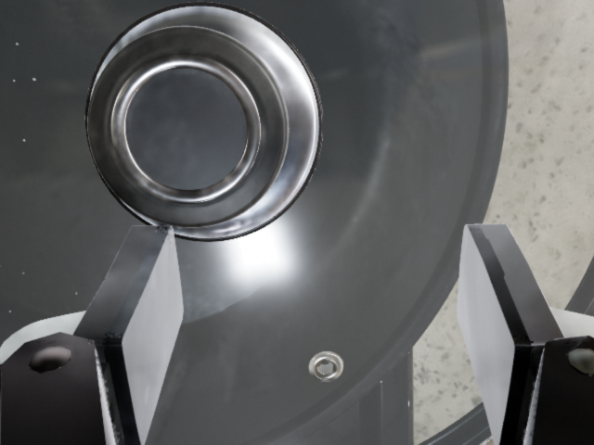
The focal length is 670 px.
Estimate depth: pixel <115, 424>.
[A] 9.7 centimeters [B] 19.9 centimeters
[A] 9.7 centimeters
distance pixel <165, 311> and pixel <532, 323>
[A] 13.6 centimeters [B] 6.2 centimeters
[B] 6.2 centimeters
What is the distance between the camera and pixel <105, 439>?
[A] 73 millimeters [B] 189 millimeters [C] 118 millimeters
[A] 73 millimeters
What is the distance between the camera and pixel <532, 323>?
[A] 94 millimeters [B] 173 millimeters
[A] 94 millimeters
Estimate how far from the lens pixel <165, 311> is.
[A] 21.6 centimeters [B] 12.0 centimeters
[B] 12.0 centimeters
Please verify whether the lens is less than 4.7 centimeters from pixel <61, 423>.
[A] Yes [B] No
[B] No
